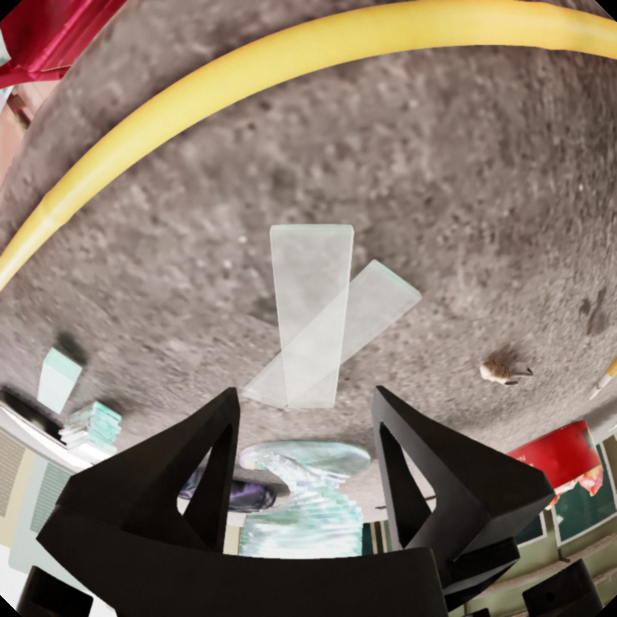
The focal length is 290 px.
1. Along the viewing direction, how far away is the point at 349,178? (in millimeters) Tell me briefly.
The point at 349,178 sits about 90 mm away.
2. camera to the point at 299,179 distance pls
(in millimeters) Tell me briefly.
That's 91 mm.
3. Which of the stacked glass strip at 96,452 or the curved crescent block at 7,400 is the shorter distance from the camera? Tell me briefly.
The stacked glass strip is nearer.
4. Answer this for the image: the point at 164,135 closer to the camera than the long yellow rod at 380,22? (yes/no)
No.
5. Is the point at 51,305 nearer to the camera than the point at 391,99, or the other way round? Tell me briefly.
Looks like the point at 391,99.
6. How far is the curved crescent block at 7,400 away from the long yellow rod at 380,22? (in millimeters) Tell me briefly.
Roughly 509 mm in a straight line.
